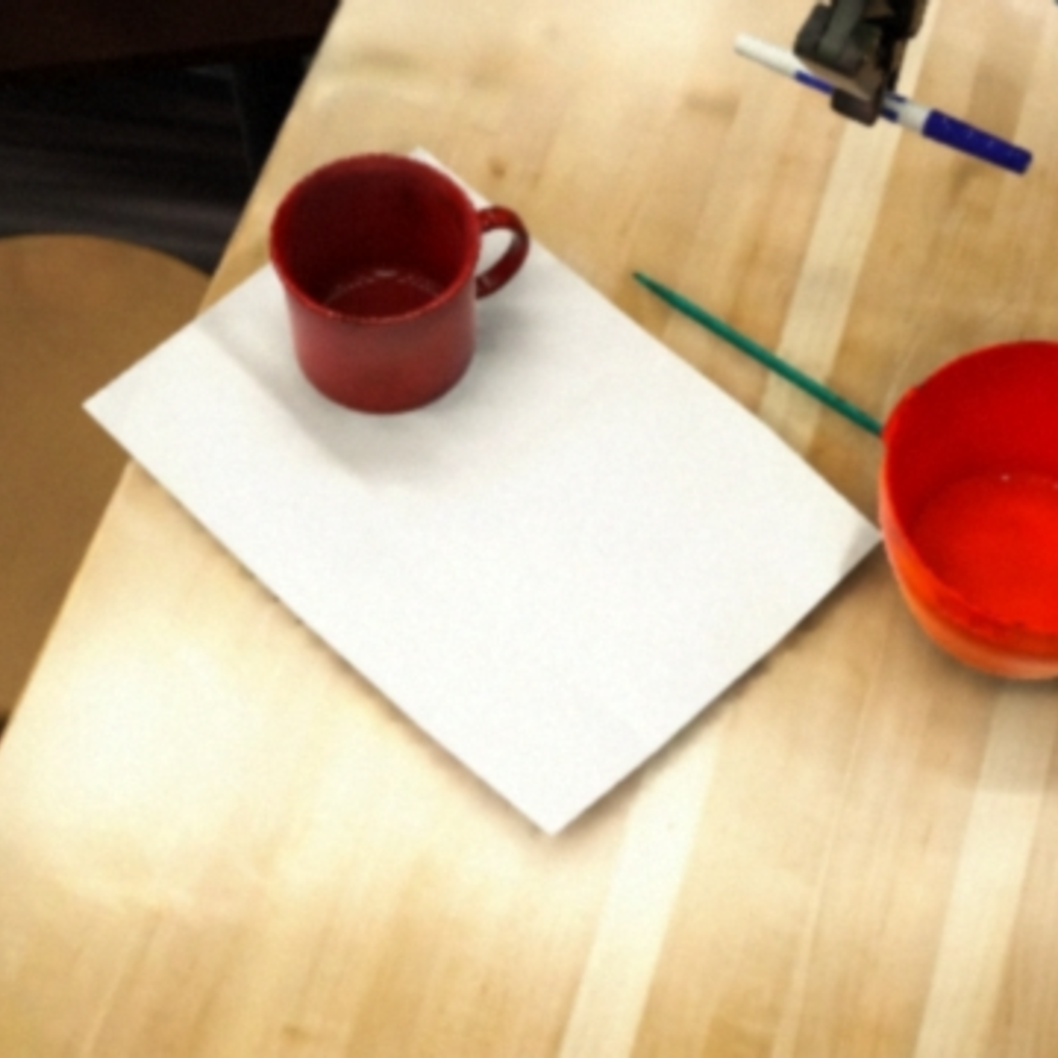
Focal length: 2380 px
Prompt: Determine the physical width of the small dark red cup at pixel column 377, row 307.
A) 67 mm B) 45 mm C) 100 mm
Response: C

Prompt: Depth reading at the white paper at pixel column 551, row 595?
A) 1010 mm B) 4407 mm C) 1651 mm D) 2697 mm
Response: A

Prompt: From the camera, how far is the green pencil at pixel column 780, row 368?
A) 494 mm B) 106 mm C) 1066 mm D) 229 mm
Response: C

